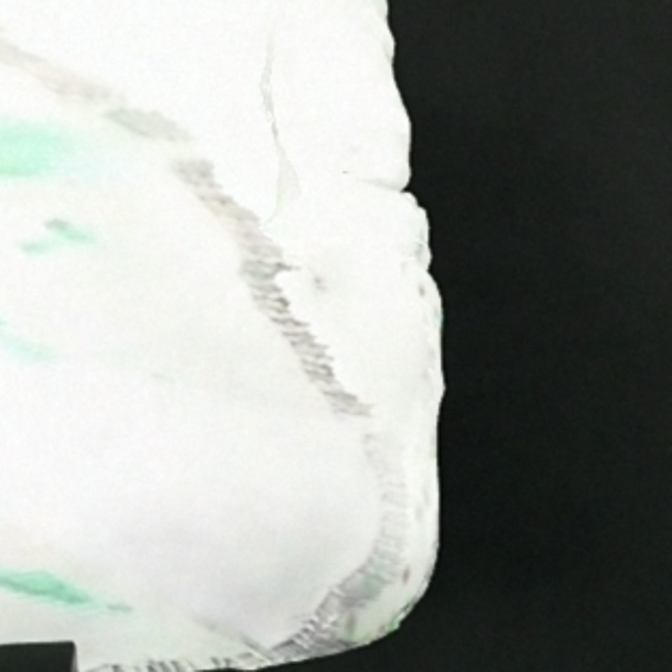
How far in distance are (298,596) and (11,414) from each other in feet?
0.162

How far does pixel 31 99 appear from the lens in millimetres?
219

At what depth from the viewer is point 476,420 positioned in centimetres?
44.2

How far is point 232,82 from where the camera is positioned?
9.36 inches

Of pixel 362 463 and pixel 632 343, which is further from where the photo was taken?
pixel 632 343

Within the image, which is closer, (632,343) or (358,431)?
(358,431)

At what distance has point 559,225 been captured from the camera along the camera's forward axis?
41.8 cm

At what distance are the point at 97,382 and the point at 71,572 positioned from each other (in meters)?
0.033

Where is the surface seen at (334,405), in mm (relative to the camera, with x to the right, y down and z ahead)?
(0, 10, 243)

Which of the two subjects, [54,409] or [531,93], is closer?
[54,409]

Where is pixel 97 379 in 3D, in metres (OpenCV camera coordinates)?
(-0.032, 0.006, 0.233)

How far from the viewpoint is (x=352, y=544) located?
9.86 inches

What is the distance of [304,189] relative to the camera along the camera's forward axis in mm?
240

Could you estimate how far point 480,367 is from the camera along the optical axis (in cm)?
43.7

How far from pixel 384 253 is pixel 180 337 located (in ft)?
0.106

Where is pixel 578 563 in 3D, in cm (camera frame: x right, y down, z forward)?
(6.2, 5.8, 45.1)

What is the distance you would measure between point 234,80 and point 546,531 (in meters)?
0.238

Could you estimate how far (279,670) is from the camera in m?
0.485

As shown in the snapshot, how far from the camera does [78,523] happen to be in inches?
9.60

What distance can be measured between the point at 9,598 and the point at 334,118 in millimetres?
83

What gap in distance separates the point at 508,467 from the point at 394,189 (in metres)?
0.202
